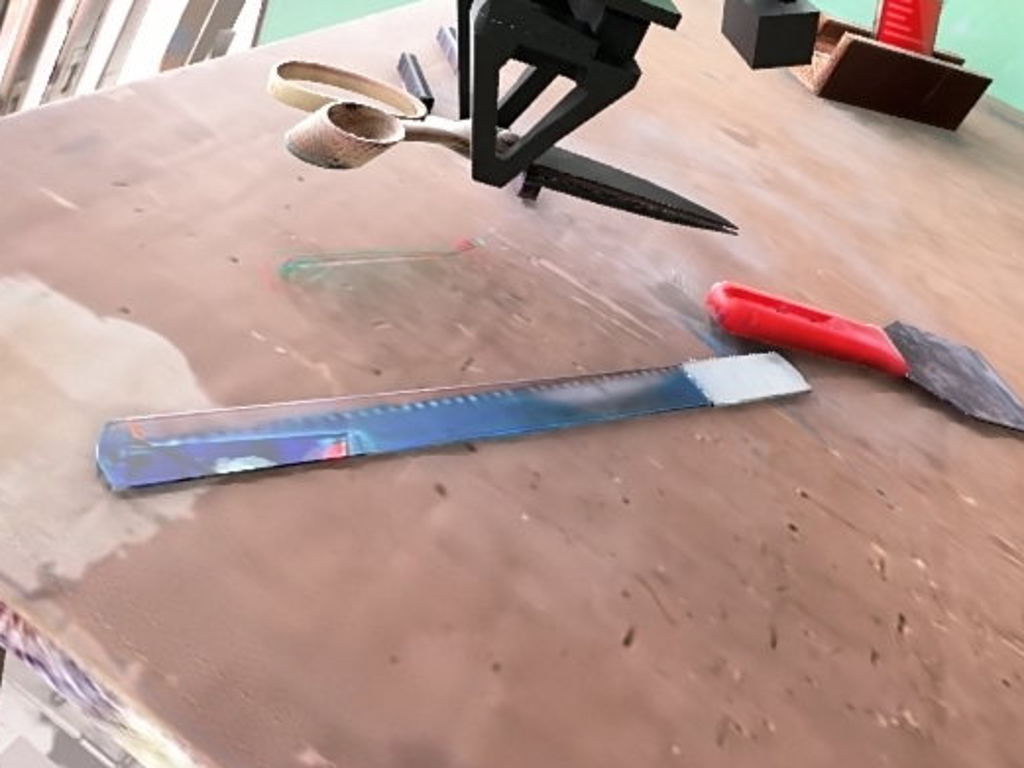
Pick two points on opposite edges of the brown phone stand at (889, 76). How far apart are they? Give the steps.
Real size ≈ 6.3 cm
Opposite edges: (879, 111), (898, 47)
Size in the image = √((898 - 879)² + (111 - 47)²) = 67 px
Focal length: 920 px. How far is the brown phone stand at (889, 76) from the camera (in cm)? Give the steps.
Distance from the camera = focal length × real size / size in the image = 920 × 6.3 / 67 = 86.5 cm
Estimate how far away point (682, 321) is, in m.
0.44
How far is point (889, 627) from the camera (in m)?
0.32
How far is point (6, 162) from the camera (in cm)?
35.7
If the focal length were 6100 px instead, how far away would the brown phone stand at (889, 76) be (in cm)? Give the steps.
Distance from the camera = focal length × real size / size in the image = 6100 × 6.3 / 67 = 573.6 cm
